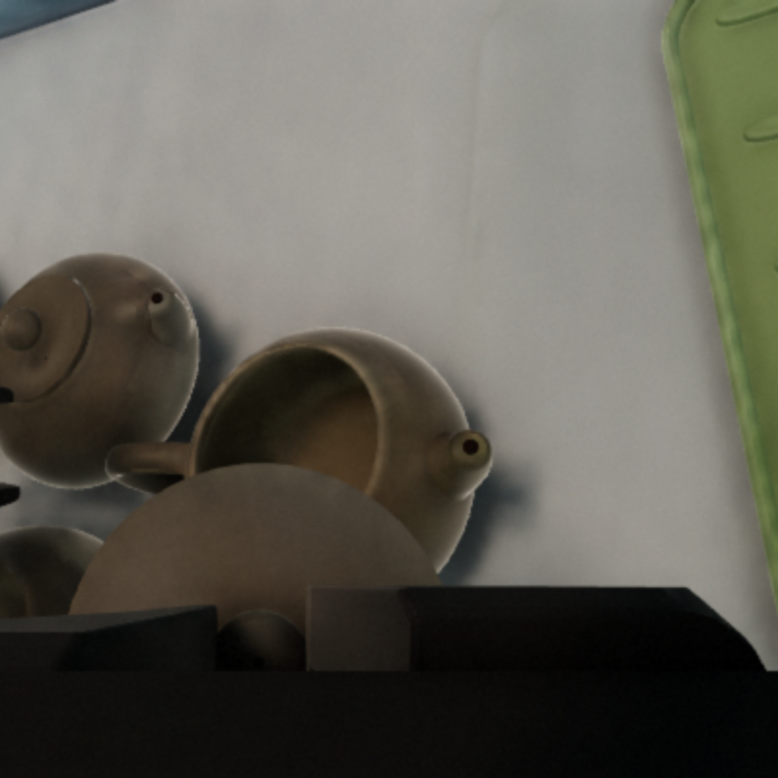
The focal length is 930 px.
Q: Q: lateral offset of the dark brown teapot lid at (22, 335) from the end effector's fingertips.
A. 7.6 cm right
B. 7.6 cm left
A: B.
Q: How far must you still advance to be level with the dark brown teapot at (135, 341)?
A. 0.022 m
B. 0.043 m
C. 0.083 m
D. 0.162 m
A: D.
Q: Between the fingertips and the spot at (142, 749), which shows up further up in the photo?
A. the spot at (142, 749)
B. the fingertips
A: B.
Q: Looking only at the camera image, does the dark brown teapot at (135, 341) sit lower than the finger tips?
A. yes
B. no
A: B.
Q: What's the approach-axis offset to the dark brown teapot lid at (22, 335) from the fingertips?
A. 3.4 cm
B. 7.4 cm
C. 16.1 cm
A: C.
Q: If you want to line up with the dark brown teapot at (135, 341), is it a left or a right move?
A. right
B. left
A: B.
